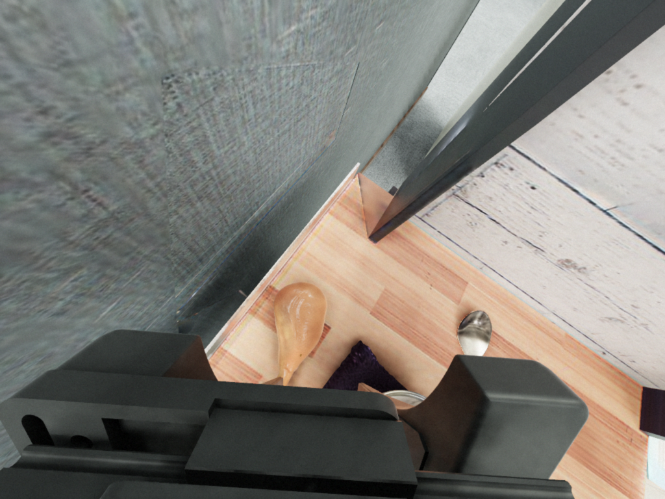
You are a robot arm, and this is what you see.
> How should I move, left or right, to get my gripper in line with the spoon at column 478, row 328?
right
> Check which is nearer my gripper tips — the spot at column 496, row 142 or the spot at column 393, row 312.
spot at column 393, row 312
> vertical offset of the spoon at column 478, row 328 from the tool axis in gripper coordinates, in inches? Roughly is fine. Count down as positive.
1
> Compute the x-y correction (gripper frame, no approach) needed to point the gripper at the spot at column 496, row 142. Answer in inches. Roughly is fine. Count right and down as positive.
3, -5
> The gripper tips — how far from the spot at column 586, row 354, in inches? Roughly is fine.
12
